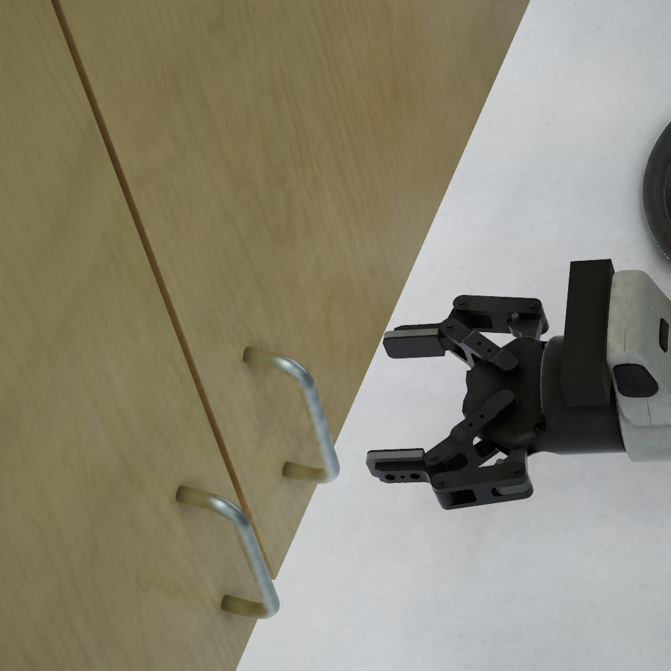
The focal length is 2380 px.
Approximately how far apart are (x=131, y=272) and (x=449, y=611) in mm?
640

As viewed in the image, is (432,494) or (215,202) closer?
(215,202)

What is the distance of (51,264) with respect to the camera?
2.970ft

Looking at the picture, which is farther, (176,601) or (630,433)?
(630,433)

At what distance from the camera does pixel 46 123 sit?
0.879 metres

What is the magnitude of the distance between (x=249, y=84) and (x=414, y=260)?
0.286 metres

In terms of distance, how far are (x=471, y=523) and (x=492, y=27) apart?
38.4 cm

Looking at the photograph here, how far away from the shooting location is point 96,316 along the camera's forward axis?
3.124 ft

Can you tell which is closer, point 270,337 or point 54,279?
point 54,279

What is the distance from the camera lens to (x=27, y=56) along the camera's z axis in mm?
854

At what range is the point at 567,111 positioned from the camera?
178.9cm

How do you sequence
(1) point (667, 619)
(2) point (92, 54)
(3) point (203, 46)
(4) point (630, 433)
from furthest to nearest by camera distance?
1. (1) point (667, 619)
2. (4) point (630, 433)
3. (3) point (203, 46)
4. (2) point (92, 54)

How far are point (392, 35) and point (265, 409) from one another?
8.13 inches

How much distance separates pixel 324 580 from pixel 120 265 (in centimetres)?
65.8

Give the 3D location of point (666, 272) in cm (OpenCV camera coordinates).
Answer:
(23.5, -4.4, 168.8)

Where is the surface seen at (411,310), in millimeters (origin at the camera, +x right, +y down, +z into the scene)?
(54, -18, 1705)

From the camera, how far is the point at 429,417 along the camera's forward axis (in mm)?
1649

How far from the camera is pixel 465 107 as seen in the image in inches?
52.82

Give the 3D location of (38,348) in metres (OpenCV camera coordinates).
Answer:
(-0.114, 0.005, 0.910)

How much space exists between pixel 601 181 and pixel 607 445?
0.341m

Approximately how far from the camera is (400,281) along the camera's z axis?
4.261 feet

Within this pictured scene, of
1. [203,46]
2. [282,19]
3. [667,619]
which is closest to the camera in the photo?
[203,46]

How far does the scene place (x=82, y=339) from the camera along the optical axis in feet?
3.098
